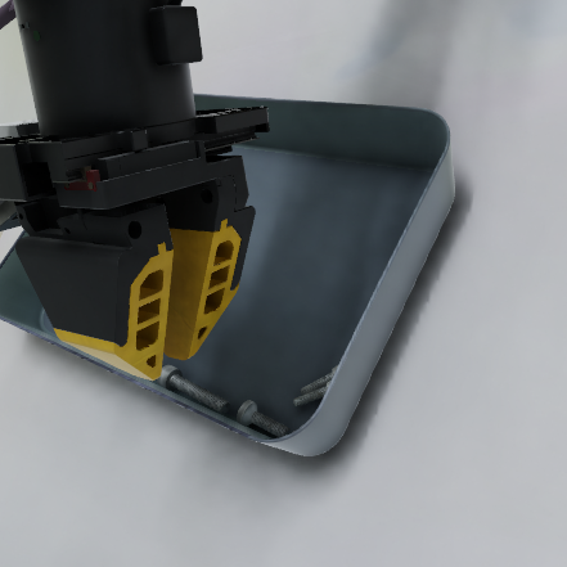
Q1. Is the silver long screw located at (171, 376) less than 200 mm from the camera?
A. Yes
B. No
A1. B.

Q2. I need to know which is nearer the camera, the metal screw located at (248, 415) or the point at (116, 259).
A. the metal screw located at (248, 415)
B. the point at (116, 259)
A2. B.

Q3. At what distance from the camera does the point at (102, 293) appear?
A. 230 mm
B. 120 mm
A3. A.

